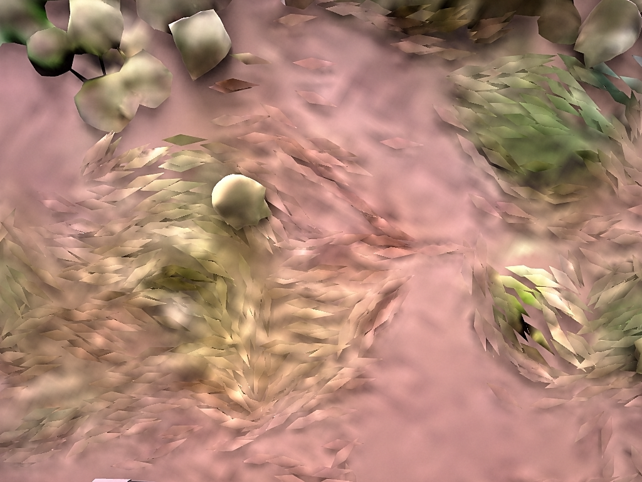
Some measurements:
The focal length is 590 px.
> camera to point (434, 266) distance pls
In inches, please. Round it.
Depth: 5 inches.
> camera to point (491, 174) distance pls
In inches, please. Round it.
Depth: 5 inches.
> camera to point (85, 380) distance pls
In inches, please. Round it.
Depth: 5 inches.
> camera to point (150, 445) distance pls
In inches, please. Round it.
Depth: 5 inches.
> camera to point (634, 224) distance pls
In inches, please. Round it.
Depth: 5 inches.
